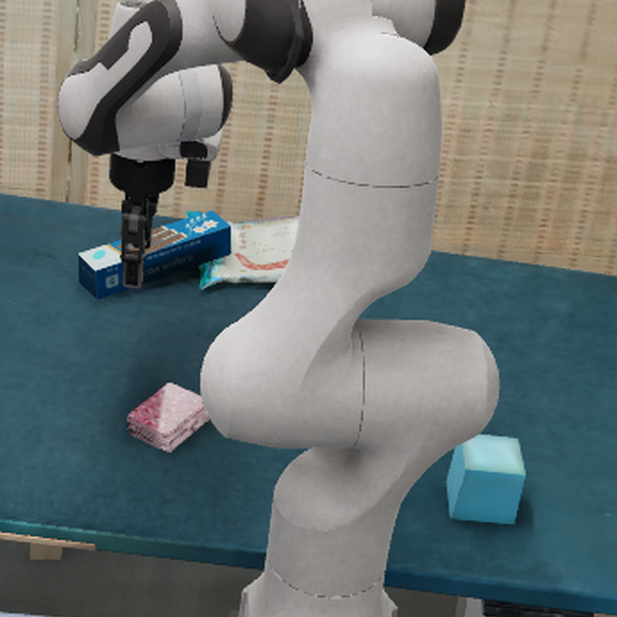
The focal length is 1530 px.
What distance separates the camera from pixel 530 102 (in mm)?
2376

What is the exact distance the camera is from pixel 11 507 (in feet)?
5.481

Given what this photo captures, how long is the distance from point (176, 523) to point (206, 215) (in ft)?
1.883

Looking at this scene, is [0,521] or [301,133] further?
[301,133]

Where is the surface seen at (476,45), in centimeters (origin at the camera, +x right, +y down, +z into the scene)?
(25.8, -40.3, 231.5)

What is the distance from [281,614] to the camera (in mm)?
1388

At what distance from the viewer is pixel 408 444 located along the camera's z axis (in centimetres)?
129.0

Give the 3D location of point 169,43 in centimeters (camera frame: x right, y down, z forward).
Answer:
(-13.0, -24.6, 141.1)

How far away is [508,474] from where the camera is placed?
5.566ft

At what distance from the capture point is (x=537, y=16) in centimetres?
230.7

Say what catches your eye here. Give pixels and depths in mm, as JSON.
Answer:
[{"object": "blue cookie box", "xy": [211, 229], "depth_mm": 2093}, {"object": "light blue cube", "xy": [471, 483], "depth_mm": 1700}]

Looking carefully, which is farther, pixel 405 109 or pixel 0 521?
pixel 0 521

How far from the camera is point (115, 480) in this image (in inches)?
67.96

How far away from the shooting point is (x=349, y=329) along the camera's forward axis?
1246 millimetres

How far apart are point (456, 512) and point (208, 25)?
0.642 m

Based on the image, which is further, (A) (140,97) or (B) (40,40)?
(B) (40,40)

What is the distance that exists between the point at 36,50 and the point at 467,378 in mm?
1196

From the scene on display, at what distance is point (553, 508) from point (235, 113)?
86.8cm
